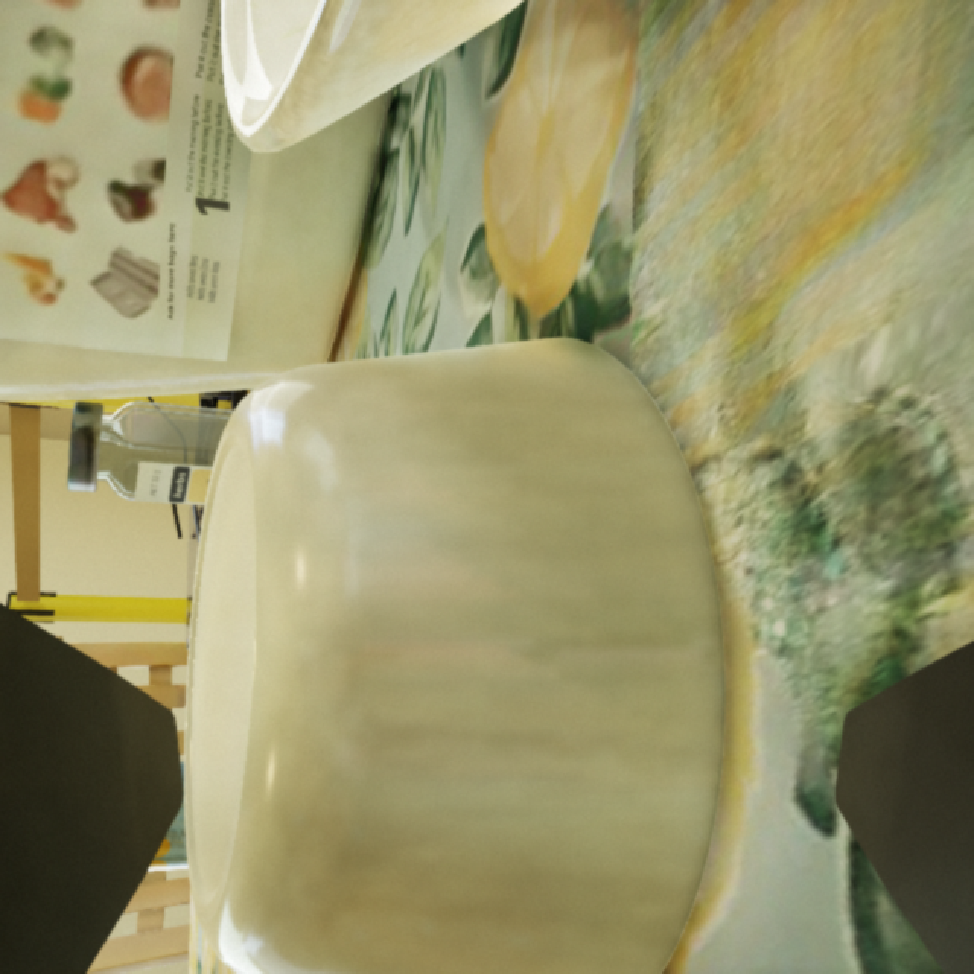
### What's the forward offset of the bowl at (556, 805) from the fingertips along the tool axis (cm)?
2.5 cm or so.

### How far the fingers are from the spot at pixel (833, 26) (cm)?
Around 10.9 cm to the spot at pixel (833, 26).

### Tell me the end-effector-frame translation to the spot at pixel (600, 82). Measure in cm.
Travel 2.2 cm to the right, 8.6 cm up and 11.8 cm forward.

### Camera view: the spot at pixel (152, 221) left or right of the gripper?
The spot at pixel (152, 221)? left.

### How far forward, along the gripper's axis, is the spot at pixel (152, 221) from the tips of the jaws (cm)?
The spot at pixel (152, 221) is 24.6 cm ahead.

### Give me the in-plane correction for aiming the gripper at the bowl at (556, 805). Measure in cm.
Shift it 0.8 cm to the right and 2.5 cm down.

